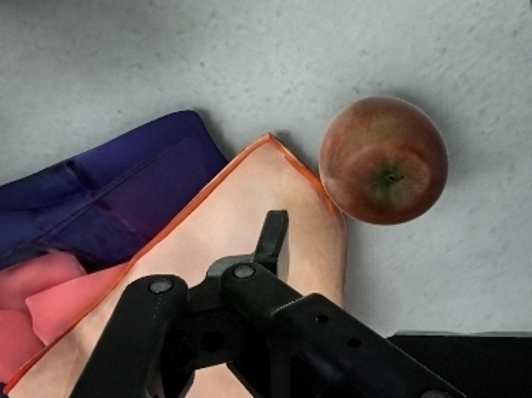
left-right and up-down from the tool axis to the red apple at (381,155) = Left: 0.005 m; up: 0.011 m
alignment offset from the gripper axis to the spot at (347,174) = Left: 0.020 m; up: 0.001 m
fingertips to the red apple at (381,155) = 0.045 m
